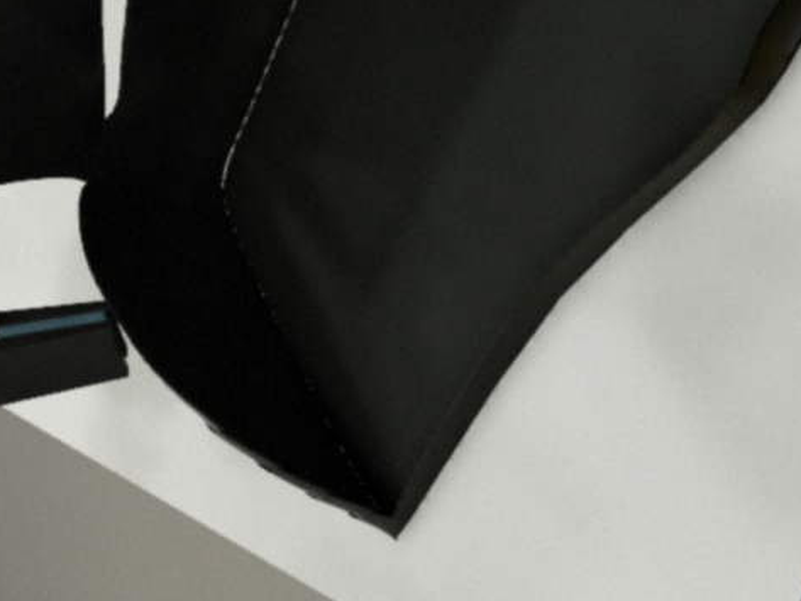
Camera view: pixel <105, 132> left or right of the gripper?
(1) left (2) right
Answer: (1) left
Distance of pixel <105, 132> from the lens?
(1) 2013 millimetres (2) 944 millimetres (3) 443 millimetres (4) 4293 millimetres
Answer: (3) 443 millimetres
